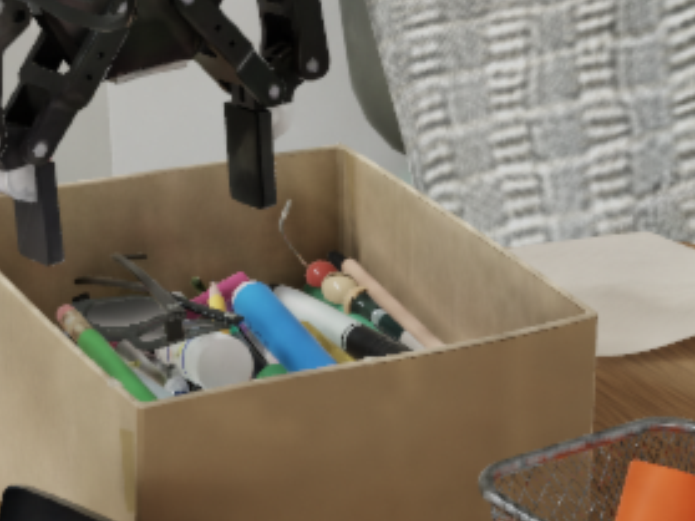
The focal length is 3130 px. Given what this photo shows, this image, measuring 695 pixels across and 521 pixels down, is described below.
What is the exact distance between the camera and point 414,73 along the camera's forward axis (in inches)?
85.17

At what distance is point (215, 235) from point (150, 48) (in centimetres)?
30.1

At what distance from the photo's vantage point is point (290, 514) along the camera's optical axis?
1192 millimetres

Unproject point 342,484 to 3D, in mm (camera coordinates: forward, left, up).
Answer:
(1199, 2, -86)

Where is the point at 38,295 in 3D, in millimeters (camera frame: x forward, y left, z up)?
(1371, 135, -15)

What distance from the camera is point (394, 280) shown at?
1.387 metres

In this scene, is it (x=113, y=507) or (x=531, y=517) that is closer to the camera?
(x=531, y=517)

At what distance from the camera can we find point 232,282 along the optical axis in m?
1.379

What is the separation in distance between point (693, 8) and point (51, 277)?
802 millimetres

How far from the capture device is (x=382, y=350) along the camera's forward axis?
1.315 metres

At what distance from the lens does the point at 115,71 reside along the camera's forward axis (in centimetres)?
110.2

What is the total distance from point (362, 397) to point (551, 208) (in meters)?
0.895

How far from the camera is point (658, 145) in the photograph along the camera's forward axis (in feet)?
6.704

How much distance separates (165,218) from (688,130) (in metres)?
0.719

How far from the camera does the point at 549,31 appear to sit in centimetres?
211.9
